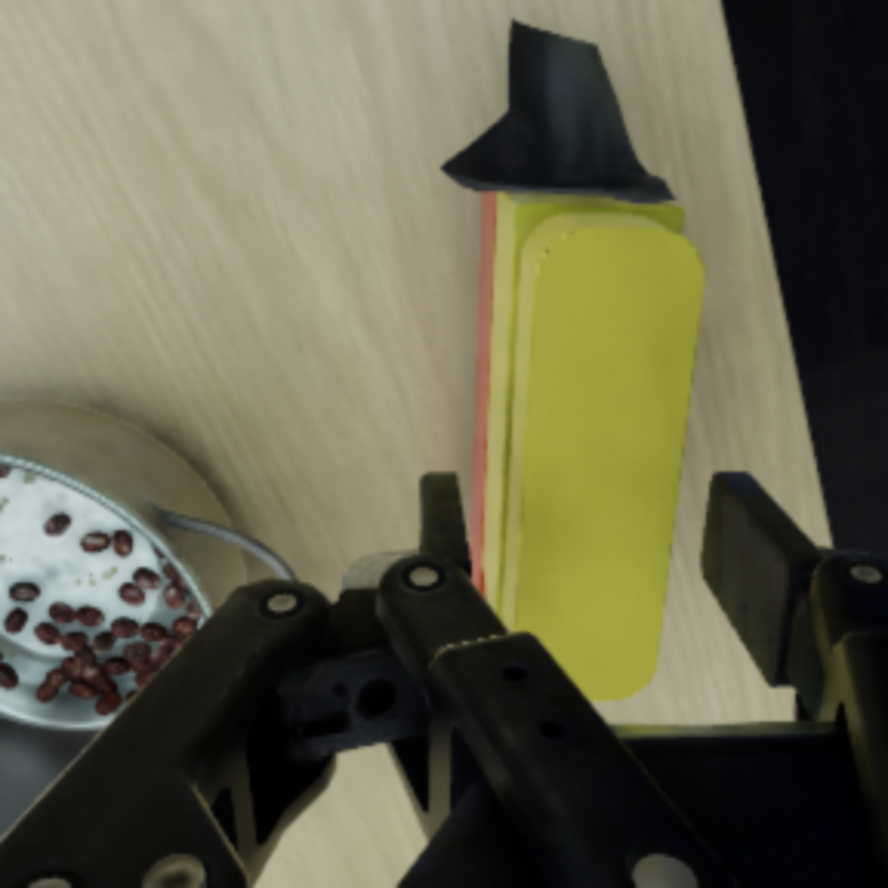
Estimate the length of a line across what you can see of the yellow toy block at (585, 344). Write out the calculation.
Actual span ≈ 13.6 cm
Edge pixels: (554, 34), (621, 699)
Span in pixels = √((621 − 554)² + (699 − 34)²) = 668 px
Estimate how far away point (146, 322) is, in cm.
24.6
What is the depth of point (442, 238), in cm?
24.0
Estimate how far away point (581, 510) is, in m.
0.163
